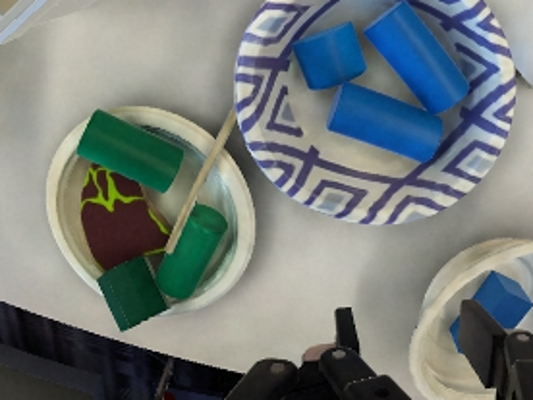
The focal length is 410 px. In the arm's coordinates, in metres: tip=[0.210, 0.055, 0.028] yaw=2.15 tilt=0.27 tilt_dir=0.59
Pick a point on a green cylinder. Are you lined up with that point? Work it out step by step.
Green cylinder: pixel (118, 145)
Spot straight below the gripper: (370, 207)
Error right in the image: about -0.141 m
Error up in the image: about 0.065 m
Image right, in the arm's axes = (cos(yaw), sin(yaw)) = (cos(2.15), sin(2.15)) = (-0.547, 0.837)
Image up, in the arm's axes = (-sin(yaw), cos(yaw)) = (-0.837, -0.547)
Move = error right * image right + error up * image up = -0.141 * (-0.547, 0.837) + 0.065 * (-0.837, -0.547) = (0.023, -0.154) m
Goal = tip + move = (0.210, 0.055) + (0.023, -0.154) = (0.233, -0.099) m
Length of the move = sqrt(0.023^2 + (-0.154)^2) = 0.156 m
Lined up (within 0.02 m)? 0.156 >= 0.02, so no
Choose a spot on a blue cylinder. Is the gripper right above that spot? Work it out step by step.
Blue cylinder: pixel (447, 84)
Spot straight below the gripper: (370, 207)
Error right in the image: about 0.037 m
Error up in the image: about 0.086 m
Image right, in the arm's axes = (cos(yaw), sin(yaw)) = (cos(2.15), sin(2.15)) = (-0.547, 0.837)
Image up, in the arm's axes = (-sin(yaw), cos(yaw)) = (-0.837, -0.547)
Move = error right * image right + error up * image up = 0.037 * (-0.547, 0.837) + 0.086 * (-0.837, -0.547) = (-0.092, -0.016) m
Goal = tip + move = (0.210, 0.055) + (-0.092, -0.016) = (0.118, 0.039) m
Length of the move = sqrt((-0.092)^2 + (-0.016)^2) = 0.093 m
Lined up (within 0.02 m)? 0.093 >= 0.02, so no
